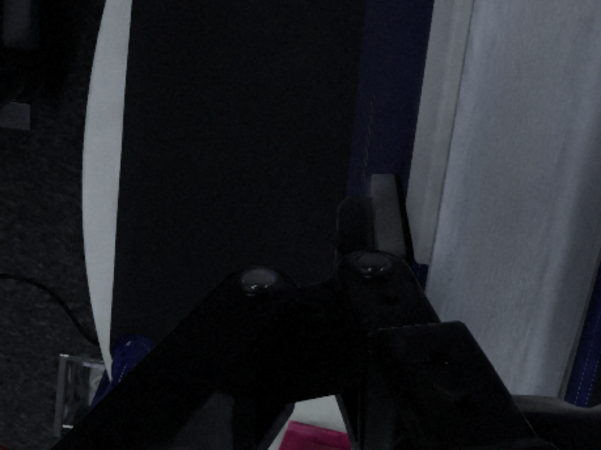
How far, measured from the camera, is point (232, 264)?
0.543 m

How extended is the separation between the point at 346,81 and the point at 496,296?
14.47 inches

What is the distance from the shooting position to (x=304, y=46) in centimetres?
47.4

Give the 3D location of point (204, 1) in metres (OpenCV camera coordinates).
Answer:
(-0.058, -0.138, 0.462)

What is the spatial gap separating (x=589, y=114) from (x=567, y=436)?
53mm

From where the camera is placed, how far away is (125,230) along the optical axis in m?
0.531

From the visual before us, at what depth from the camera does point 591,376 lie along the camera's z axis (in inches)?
5.27

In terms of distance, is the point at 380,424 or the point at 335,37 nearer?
the point at 380,424

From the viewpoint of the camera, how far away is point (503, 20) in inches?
4.34

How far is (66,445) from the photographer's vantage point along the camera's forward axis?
86 millimetres

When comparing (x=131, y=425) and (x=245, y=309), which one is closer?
(x=131, y=425)

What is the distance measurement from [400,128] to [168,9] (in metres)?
0.335

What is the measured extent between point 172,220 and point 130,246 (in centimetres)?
3.6

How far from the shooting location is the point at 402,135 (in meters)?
0.160

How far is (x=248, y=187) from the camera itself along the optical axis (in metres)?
0.517

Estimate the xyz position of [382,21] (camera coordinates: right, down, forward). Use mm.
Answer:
(27, -67, 241)

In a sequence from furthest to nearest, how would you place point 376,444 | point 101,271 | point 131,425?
point 101,271
point 376,444
point 131,425
